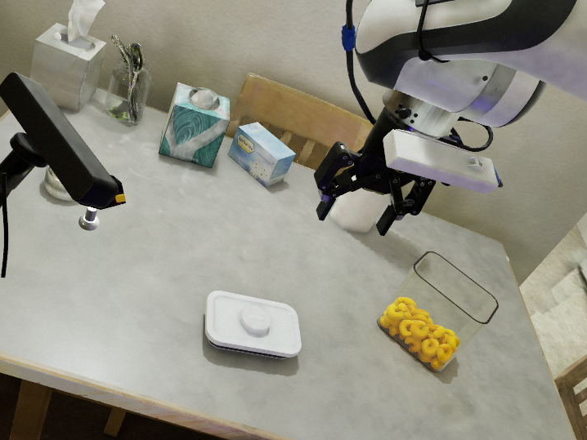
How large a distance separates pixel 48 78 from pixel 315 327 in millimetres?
746

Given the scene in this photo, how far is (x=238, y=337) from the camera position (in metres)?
0.901

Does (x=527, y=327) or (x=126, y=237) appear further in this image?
(x=527, y=327)

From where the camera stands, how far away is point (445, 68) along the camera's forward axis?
1.641 feet

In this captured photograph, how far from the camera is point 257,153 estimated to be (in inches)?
50.25

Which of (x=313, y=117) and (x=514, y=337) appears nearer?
(x=514, y=337)

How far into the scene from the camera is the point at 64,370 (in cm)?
78.1

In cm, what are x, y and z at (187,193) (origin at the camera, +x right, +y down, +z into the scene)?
(-21.5, -5.5, 116.9)

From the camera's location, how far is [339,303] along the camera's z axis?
1.101 meters

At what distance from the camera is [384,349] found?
1.054 meters

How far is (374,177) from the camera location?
2.297ft

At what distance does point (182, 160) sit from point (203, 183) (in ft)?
0.256

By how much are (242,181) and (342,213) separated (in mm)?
232

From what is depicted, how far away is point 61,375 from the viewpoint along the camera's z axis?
0.774 meters

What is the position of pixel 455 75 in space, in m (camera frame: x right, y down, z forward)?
(0.143, -0.128, 0.504)

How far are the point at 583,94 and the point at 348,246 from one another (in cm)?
90.6

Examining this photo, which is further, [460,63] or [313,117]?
[313,117]

